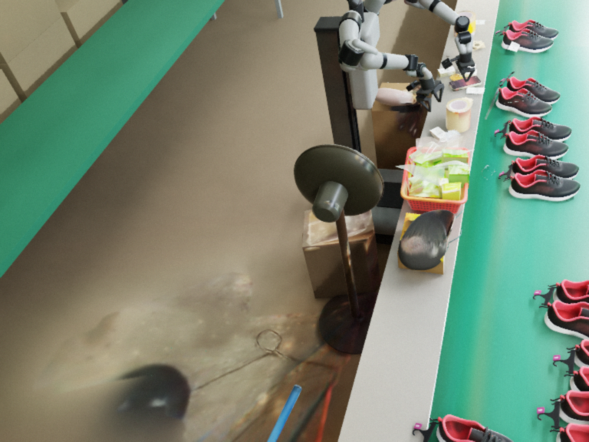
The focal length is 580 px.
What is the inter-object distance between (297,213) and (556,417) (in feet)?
6.944

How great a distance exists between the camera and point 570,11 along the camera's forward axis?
327.3 cm

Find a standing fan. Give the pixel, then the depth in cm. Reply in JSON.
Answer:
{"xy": [350, 190], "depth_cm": 237.5}

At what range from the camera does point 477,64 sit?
9.978 feet

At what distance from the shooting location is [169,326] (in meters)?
3.122

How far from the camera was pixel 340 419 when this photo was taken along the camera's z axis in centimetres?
258.3

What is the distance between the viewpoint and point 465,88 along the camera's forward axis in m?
2.904

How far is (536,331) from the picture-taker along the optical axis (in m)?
1.923

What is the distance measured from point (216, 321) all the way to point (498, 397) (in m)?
1.661

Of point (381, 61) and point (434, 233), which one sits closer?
point (434, 233)

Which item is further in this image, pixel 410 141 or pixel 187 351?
pixel 410 141

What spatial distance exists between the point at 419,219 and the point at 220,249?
1.583 m

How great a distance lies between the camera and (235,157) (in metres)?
4.064

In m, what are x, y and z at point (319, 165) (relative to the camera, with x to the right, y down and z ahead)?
(0.100, -0.223, 2.345)

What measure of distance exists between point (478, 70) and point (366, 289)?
1261mm

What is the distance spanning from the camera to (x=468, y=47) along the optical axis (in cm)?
270.3

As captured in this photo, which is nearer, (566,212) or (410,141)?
(566,212)

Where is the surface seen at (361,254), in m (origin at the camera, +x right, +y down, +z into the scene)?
(0.323, 0.161, 2.817)
